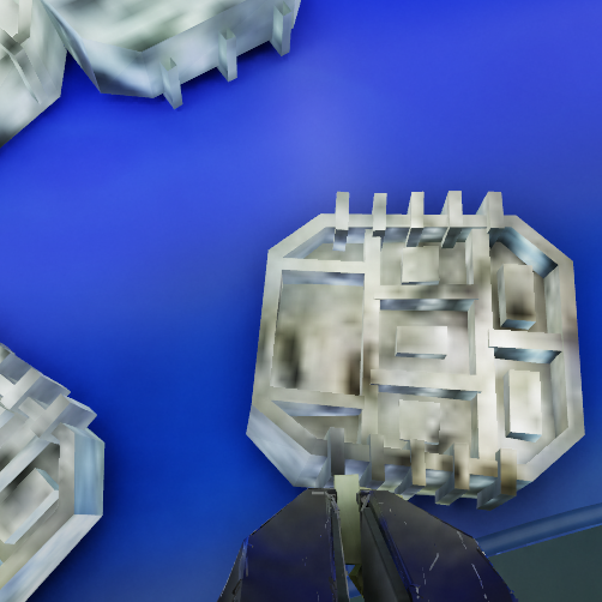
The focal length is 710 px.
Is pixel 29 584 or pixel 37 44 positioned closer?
pixel 29 584

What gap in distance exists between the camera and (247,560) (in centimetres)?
5.6

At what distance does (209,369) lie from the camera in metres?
0.116

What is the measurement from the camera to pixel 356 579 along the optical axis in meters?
0.084

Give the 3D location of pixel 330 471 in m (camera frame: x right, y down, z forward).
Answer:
(0.004, 0.023, 0.094)

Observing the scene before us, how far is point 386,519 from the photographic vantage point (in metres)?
0.069

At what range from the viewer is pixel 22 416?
0.104 meters

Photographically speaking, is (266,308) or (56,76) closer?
(266,308)

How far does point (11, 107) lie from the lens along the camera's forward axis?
12.7cm

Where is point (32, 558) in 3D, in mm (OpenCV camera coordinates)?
(-34, 33, 90)

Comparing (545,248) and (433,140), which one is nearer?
(545,248)

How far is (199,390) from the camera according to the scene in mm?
115

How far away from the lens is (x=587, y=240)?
12.5 centimetres

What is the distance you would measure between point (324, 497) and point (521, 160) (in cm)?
8.1

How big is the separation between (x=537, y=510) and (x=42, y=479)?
73 mm

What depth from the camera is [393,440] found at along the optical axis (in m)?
0.102

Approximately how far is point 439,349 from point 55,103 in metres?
0.085

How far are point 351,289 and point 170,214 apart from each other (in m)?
0.037

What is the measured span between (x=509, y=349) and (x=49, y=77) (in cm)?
9.3

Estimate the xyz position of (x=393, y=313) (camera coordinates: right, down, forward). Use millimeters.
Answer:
(14, 2, 109)

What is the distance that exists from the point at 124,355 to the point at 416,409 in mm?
49
